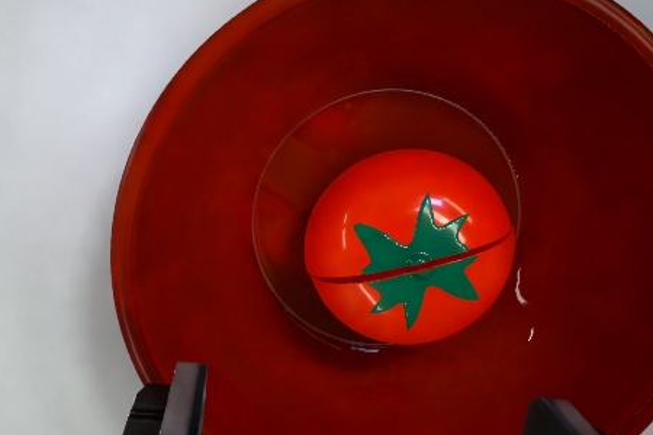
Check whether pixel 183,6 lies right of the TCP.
No.
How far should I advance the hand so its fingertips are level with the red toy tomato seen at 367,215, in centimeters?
5.3 cm.
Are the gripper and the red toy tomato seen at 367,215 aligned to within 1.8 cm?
No.
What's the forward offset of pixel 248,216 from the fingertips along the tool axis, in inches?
3.8 in.
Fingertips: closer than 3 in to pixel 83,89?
No.
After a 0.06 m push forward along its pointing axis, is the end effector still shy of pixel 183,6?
Yes.
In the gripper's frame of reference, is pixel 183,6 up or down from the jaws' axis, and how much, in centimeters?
8.5 cm up.
